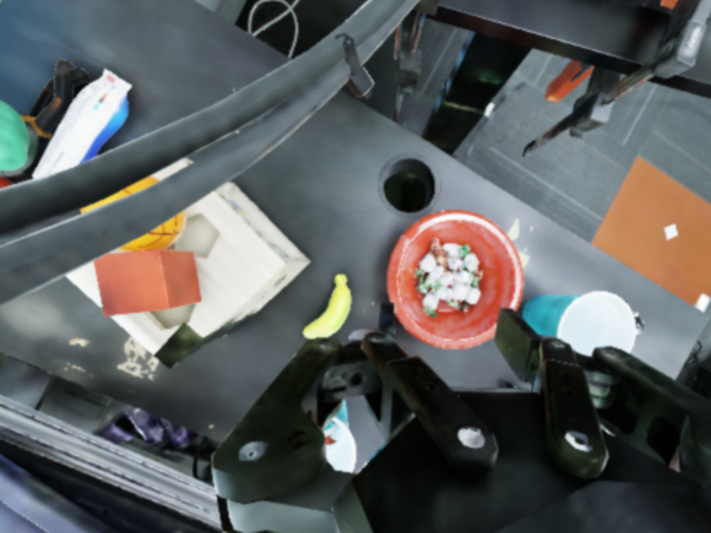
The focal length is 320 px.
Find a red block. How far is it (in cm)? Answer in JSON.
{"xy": [139, 293], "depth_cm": 23.8}
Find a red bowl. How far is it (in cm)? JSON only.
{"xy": [488, 238], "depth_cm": 42.0}
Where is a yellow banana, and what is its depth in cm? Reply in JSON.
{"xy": [313, 330], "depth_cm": 41.4}
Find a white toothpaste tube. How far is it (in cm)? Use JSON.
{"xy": [102, 105], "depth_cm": 36.8}
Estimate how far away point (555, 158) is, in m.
1.228
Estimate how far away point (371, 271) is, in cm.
44.3
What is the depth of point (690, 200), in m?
1.305
